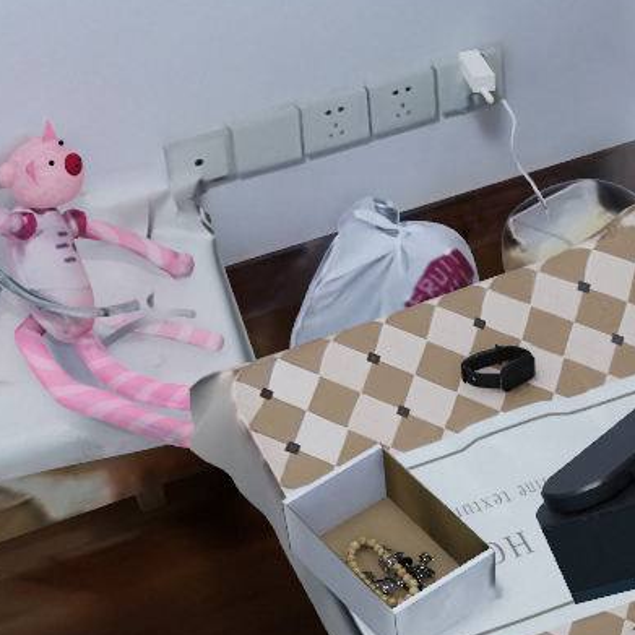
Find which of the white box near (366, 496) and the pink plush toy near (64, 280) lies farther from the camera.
pink plush toy
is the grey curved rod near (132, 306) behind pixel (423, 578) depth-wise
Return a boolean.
true
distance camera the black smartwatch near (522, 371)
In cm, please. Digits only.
296
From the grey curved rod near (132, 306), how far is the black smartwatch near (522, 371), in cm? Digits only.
58
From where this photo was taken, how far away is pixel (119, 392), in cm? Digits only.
334
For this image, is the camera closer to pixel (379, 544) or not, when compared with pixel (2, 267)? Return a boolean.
true
